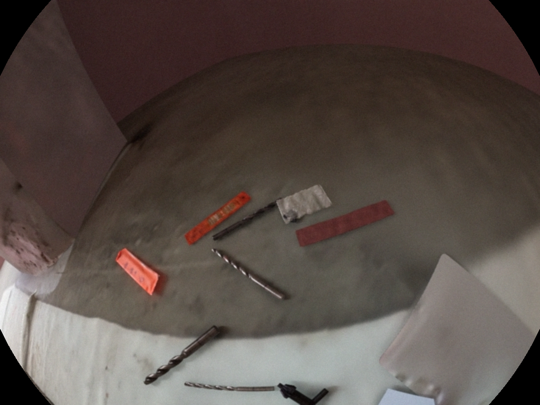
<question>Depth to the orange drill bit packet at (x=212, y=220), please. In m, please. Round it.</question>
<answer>Depth: 0.27 m.</answer>
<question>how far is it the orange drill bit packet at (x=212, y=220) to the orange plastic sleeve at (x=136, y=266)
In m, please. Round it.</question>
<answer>approx 0.14 m</answer>
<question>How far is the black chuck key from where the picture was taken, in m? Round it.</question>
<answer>0.11 m or so.</answer>
